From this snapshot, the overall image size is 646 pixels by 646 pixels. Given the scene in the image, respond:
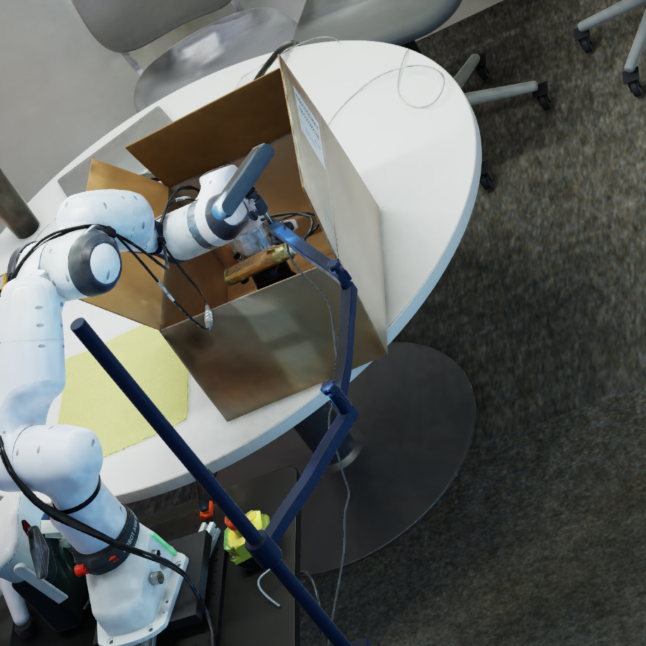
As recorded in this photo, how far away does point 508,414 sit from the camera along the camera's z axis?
4343 mm

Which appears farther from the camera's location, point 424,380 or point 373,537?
point 424,380

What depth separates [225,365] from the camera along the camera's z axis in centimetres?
352.8

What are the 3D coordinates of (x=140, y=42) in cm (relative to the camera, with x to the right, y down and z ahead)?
(-51.5, -79.1, 526.4)

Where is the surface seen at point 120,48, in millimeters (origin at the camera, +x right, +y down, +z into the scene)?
(-572, -773, 5264)

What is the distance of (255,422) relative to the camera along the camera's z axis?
3.584 meters

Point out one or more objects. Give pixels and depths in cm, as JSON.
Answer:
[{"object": "chair", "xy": [585, 26], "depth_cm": 512.9}]

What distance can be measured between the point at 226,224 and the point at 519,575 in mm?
1089

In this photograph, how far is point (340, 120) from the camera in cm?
417.4

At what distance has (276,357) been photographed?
11.543 feet

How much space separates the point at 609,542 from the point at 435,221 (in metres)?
0.786

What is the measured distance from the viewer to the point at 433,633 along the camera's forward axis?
399.2cm

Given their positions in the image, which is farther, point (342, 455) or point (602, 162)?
point (602, 162)

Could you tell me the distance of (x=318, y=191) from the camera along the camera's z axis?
3412mm

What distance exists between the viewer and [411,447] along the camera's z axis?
14.447 feet

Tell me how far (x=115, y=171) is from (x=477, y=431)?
112.4 centimetres

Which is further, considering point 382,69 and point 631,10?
point 631,10

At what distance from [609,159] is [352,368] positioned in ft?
5.011
